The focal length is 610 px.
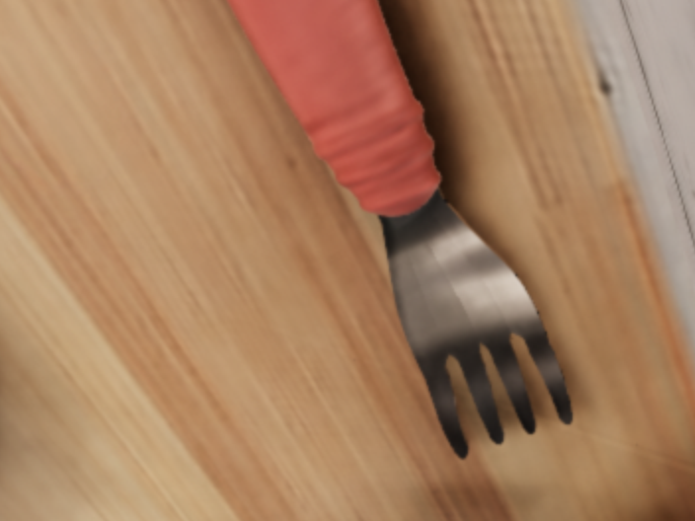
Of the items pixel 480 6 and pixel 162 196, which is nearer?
pixel 480 6

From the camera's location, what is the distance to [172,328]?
0.132 metres

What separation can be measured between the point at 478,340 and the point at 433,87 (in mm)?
48

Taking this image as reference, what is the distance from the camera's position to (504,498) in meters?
0.130

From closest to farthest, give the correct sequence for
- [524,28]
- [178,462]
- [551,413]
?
[524,28] < [551,413] < [178,462]

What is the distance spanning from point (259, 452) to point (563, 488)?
0.069 metres

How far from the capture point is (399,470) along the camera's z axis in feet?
0.437

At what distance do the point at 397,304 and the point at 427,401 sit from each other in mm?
25

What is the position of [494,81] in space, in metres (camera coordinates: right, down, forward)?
(0.025, -0.030, 0.102)

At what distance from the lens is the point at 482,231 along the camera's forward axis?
4.38 inches

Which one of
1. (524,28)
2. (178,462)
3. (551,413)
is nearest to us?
(524,28)

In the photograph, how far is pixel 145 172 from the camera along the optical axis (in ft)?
0.397

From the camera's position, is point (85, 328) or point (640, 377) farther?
point (85, 328)

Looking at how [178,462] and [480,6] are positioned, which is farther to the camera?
[178,462]

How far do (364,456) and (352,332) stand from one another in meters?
0.031

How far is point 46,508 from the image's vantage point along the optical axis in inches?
6.12

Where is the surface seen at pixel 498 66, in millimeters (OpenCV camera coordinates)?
(26, -33, 102)

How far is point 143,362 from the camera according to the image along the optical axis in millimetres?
136

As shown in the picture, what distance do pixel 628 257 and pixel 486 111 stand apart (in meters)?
0.038

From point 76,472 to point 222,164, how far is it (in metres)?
0.084

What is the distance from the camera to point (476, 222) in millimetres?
111

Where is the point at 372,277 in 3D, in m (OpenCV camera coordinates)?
(0.005, 0.003, 0.119)

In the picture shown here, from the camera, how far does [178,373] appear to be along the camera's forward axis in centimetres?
13.5
